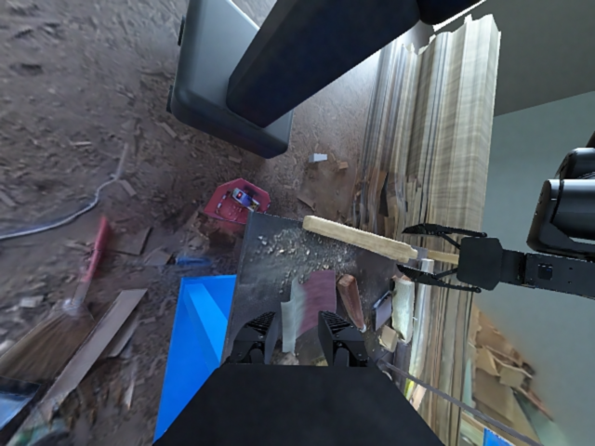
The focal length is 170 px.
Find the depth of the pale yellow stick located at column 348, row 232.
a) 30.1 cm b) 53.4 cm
a
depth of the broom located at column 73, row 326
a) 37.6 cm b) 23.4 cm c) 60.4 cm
c
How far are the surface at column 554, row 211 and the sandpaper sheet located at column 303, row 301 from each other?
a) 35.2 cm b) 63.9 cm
a
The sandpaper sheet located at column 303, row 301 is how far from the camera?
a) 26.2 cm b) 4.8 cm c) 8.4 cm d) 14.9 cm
a
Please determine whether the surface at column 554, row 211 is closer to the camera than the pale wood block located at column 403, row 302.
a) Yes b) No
a
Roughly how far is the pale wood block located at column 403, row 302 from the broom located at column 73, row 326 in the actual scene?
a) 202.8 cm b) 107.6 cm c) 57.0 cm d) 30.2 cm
b
